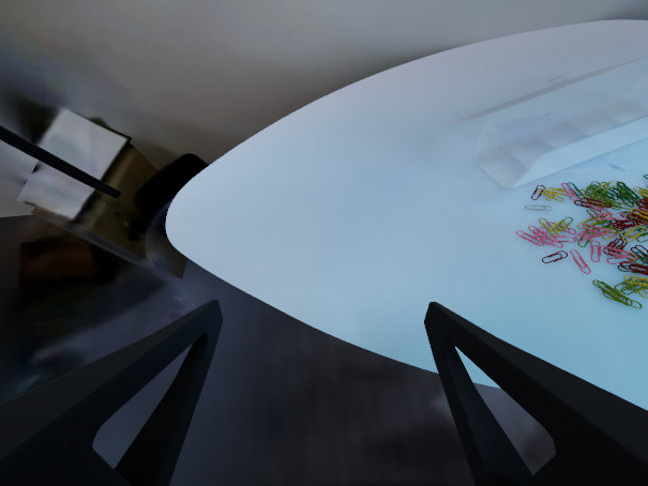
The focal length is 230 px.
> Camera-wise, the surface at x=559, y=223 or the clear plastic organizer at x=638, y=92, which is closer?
the surface at x=559, y=223
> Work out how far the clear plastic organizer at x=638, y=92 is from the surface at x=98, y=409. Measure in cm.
58.2 centimeters
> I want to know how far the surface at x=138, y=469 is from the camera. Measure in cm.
7.3 centimeters
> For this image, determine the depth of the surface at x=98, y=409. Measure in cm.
5.3 centimeters
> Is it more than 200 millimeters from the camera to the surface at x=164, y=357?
no
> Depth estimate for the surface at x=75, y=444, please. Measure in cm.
4.8 centimeters
